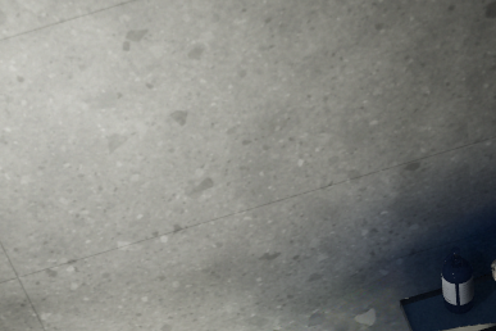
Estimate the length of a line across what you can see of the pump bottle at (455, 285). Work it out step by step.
Physical size ≈ 7.2 cm
Edge pixels: (442, 287), (473, 284)
Apparent size = √((473 - 442)² + (287 - 284)²) = 31 px
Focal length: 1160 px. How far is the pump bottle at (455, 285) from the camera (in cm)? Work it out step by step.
Distance = focal length × physical size / apparent size = 1160 × 7.2 / 31 = 269.4 cm
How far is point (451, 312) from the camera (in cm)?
275.8
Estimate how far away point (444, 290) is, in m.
2.724
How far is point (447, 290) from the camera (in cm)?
270.3
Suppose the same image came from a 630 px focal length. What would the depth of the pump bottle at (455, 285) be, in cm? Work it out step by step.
Distance = focal length × physical size / apparent size = 630 × 7.2 / 31 = 146.3 cm
